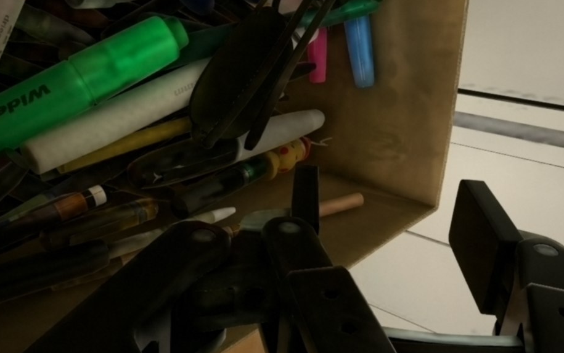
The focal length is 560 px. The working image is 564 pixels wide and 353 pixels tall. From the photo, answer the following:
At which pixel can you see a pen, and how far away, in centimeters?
(221, 182), 25.6 centimeters

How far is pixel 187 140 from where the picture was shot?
0.225 m

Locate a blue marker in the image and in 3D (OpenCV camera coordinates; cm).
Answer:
[360,62], at (4.0, -5.8, 28.2)

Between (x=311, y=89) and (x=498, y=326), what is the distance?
0.210 meters

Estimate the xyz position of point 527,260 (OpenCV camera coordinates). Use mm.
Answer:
(52, 18, 118)

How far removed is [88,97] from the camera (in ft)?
0.605

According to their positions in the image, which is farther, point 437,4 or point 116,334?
point 437,4

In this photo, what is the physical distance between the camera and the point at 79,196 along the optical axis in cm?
18.5

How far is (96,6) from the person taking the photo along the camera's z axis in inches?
7.36

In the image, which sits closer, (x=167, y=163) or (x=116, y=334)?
(x=116, y=334)

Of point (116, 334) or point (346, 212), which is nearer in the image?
point (116, 334)

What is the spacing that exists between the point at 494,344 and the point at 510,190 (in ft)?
6.706

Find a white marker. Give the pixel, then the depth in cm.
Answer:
[163, 99], 20.4 cm

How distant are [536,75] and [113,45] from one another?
1.963 m

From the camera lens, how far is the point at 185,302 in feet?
0.406

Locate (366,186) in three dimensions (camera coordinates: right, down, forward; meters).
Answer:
(0.047, 0.006, 0.311)

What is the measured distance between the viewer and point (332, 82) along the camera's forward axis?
0.311 meters

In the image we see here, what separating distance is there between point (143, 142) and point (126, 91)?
0.066 feet

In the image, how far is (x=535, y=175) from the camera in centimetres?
193.8

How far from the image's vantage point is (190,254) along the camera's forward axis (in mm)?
112
